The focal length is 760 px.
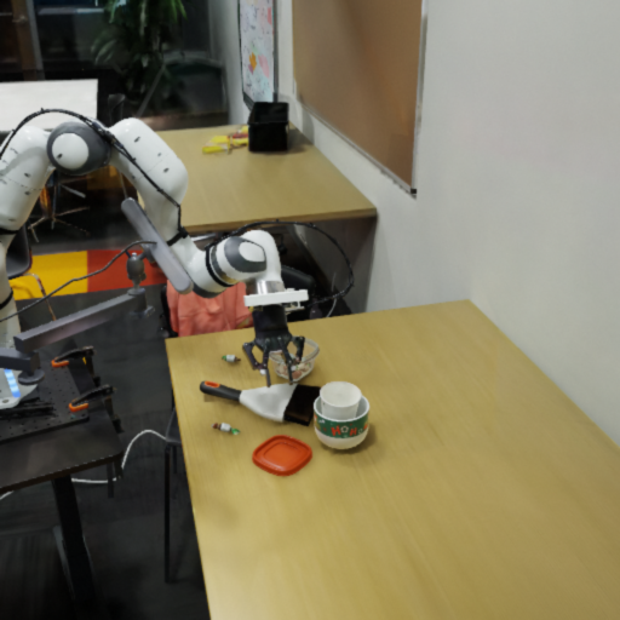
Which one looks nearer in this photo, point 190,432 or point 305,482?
point 305,482

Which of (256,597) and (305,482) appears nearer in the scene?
(256,597)

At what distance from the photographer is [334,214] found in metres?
2.990

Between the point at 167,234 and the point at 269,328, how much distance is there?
0.989 ft

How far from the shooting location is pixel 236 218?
9.575 ft

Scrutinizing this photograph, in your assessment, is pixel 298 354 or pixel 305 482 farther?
pixel 298 354

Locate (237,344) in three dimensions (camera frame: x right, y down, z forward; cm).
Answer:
(-19.5, 9.3, 205.5)

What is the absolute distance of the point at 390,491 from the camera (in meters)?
1.513

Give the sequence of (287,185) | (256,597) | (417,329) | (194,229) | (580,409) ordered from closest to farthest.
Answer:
(256,597) → (580,409) → (417,329) → (194,229) → (287,185)

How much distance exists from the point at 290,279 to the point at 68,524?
3.075 feet

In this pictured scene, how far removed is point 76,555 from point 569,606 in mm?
1303

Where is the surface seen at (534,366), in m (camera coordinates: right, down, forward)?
(0.570, 0.143, 1.928)

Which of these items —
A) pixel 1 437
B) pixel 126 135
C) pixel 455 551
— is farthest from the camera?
pixel 1 437

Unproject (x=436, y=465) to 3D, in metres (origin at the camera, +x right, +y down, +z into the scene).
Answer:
(0.263, 0.324, 1.582)

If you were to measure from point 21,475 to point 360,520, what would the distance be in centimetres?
69.7

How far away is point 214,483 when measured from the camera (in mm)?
1542

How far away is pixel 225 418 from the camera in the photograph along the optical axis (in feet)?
5.730

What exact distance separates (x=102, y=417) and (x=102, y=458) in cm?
15.3

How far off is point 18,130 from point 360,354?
990 millimetres

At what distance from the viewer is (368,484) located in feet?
5.022

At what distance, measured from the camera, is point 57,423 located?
1.691 m

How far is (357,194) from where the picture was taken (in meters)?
3.178

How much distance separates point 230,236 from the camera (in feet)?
5.393
